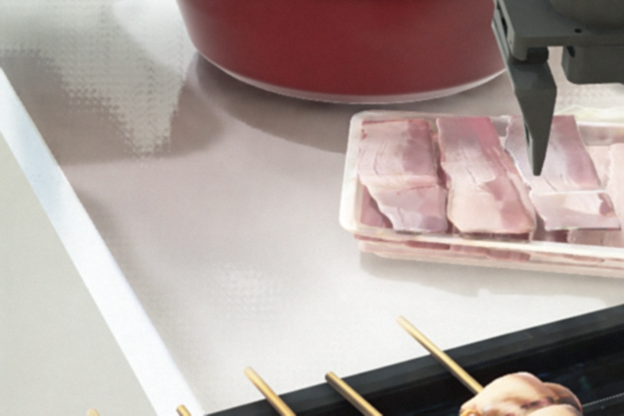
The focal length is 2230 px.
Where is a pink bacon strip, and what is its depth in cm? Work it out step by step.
Location: (471, 173)
Edge pixels: (447, 179), (519, 172)
Size in pixels = √((519 - 447)² + (179 - 172)²) = 72 px
Real size ≈ 4.1 cm
Depth = focal length · real size / size in pixels = 2230 · 4.1 / 72 = 127.0 cm
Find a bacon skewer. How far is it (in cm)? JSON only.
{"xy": [508, 397], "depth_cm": 95.6}
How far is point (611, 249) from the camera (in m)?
1.131
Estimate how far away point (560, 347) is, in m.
1.035
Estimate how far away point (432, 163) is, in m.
1.210
